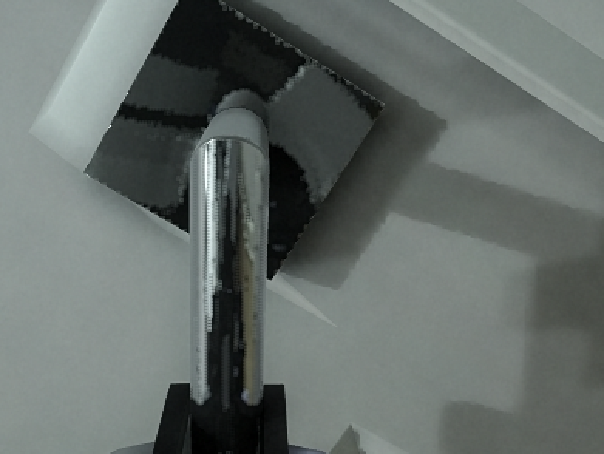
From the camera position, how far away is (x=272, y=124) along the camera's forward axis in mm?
199

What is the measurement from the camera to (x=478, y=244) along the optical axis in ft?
0.737

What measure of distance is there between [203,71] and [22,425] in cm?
13.9

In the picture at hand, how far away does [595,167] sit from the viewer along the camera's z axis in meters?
0.219

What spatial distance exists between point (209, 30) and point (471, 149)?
8.8 centimetres

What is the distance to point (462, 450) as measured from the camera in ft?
0.808

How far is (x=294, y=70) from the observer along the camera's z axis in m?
0.195

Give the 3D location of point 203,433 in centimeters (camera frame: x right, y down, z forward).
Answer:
(-2.4, 5.0, 16.6)

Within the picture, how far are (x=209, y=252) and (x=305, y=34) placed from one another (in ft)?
0.272

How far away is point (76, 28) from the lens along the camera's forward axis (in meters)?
0.199

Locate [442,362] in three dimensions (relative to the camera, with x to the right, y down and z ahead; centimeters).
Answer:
(4.7, 4.5, 23.6)

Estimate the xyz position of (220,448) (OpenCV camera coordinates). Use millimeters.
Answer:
(-20, 53, 165)

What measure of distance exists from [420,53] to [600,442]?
15.0 cm

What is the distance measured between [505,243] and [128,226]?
12.1cm

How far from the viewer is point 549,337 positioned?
0.772 feet

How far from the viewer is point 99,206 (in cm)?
21.4

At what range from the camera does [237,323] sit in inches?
6.18

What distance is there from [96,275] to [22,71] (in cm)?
6.7
